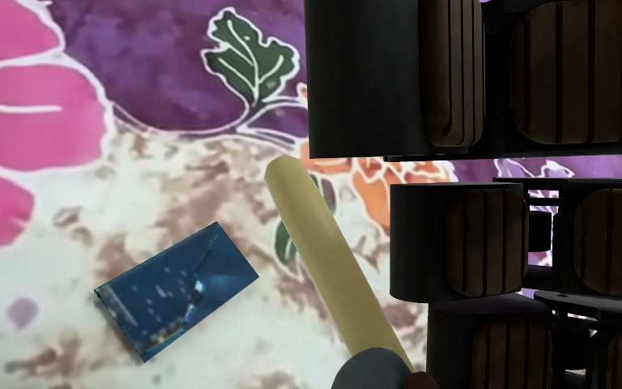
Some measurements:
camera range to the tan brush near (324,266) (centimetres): 9.7
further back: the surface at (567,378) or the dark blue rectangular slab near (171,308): dark blue rectangular slab near (171,308)
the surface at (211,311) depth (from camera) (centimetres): 17.9
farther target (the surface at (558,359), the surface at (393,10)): surface at (558,359)
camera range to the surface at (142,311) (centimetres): 17.1
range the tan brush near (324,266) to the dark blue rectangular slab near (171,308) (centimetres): 9.8
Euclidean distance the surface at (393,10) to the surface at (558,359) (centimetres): 8.8
